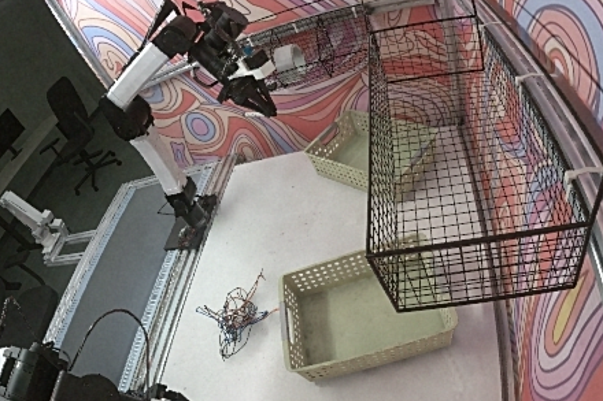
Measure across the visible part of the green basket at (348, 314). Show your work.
Physical size ≈ 21.6 cm
Edge pixels: (347, 253), (377, 365)
Apparent size = √((377 - 347)² + (365 - 253)²) = 116 px
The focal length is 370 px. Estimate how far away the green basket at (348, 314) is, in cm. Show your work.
Distance = focal length · physical size / apparent size = 370 · 21.6 / 116 = 68.9 cm
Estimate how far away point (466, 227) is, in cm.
72.9
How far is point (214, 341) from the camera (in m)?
0.791
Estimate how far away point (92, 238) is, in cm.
128.7
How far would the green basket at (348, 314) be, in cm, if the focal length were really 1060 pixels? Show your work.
Distance = focal length · physical size / apparent size = 1060 · 21.6 / 116 = 197.4 cm
